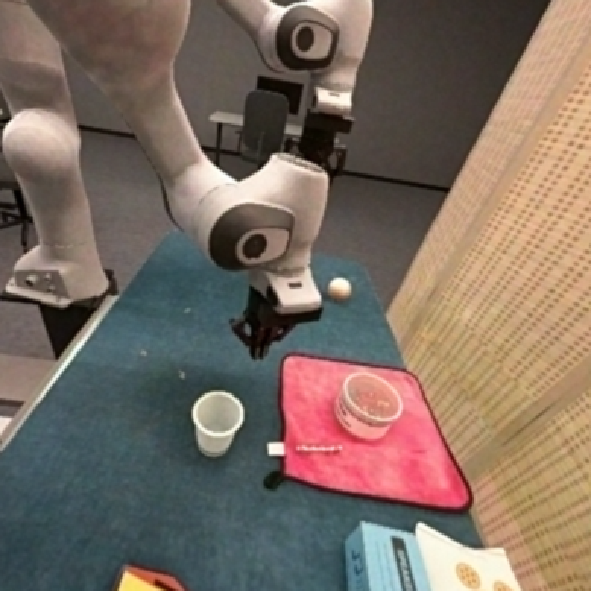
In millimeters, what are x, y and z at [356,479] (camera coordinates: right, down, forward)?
(88, 307, 518)

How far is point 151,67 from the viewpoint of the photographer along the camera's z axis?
0.749ft

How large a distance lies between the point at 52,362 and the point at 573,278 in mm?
1380

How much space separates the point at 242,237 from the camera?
33.4 cm

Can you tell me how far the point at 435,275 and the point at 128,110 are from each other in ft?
4.513

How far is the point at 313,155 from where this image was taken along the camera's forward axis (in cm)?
71.8

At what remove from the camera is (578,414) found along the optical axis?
102.7cm

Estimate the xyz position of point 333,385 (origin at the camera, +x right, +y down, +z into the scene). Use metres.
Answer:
(0.066, 0.197, 0.675)

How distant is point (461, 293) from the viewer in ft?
4.298

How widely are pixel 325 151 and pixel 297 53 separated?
19.3cm

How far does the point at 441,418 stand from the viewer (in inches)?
56.13

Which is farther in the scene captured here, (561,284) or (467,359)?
(467,359)

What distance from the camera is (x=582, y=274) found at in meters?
1.028

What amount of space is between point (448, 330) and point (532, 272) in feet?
1.142

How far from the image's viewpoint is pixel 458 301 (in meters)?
1.322

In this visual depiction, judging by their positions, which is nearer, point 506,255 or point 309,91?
point 309,91

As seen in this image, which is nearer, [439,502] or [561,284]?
[439,502]
